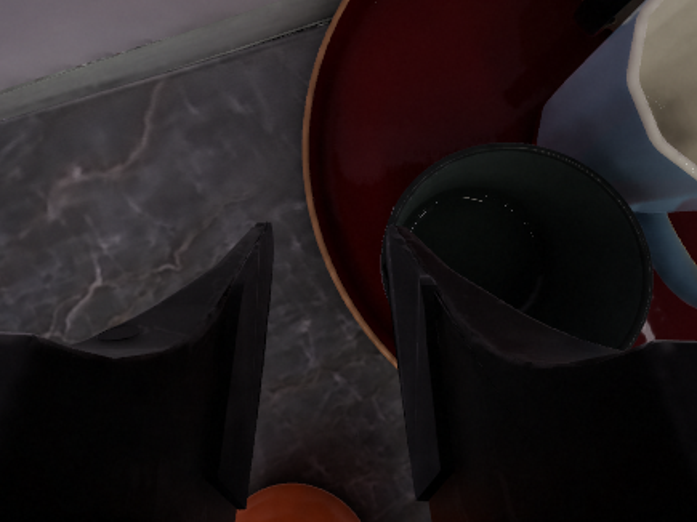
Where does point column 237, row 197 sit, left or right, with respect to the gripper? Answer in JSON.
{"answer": "left"}
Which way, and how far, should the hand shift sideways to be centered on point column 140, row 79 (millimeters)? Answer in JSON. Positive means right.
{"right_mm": -108}
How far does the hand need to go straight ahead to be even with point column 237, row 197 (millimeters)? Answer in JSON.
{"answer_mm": 91}
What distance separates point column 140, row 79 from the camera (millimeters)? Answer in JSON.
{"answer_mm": 301}
